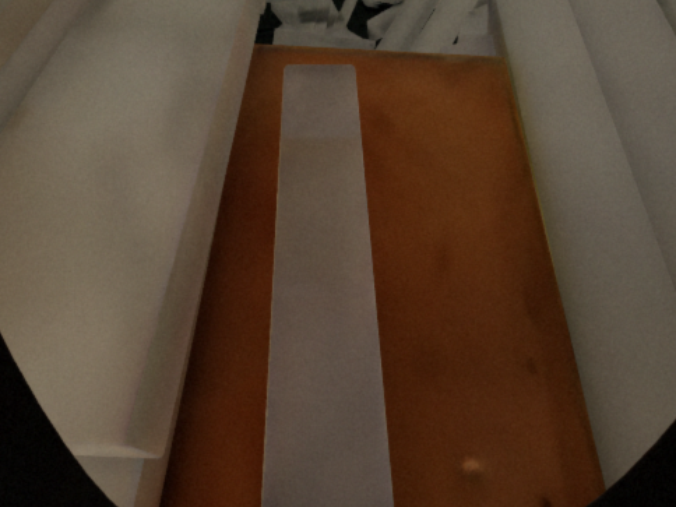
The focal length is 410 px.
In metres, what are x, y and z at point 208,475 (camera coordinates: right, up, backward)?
(-0.051, -0.087, -0.158)

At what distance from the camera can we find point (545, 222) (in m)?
0.25

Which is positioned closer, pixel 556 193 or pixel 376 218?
pixel 376 218

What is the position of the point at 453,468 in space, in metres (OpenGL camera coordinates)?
(0.045, -0.085, -0.164)

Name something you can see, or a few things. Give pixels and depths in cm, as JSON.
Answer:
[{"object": "white foam bar", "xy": [307, 398], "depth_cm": 10.0}]

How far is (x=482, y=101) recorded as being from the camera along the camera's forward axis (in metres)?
0.29

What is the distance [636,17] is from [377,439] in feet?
1.27

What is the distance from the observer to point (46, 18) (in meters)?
0.20

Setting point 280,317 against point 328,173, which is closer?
point 280,317

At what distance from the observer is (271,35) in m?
1.49

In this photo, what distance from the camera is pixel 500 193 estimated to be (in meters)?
0.24

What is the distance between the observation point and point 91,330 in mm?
125

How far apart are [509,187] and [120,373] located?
0.22 metres

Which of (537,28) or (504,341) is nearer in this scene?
(504,341)

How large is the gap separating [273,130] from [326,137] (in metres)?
0.13

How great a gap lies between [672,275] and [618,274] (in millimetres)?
43

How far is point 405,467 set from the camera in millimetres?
163

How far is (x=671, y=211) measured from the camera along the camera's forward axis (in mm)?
254
